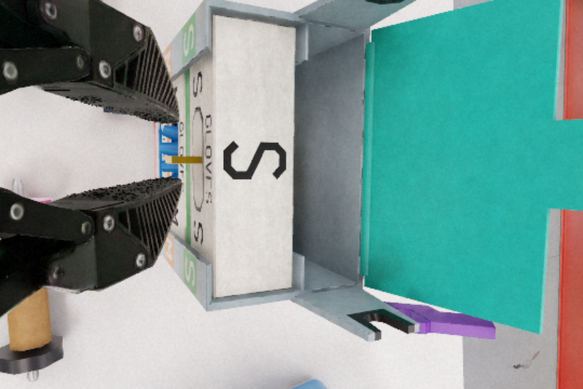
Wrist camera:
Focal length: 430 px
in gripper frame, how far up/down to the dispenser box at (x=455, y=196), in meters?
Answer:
down: 0.022
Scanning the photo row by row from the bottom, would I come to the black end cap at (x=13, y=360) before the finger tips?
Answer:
yep
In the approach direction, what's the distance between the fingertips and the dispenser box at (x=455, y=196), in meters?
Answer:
0.023
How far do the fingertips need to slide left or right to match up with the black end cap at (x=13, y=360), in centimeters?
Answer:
left: 18.6
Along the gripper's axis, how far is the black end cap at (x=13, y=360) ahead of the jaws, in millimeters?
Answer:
102
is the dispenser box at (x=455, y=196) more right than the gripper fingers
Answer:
yep
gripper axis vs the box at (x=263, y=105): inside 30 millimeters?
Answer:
nope
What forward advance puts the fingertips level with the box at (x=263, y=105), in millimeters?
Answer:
26
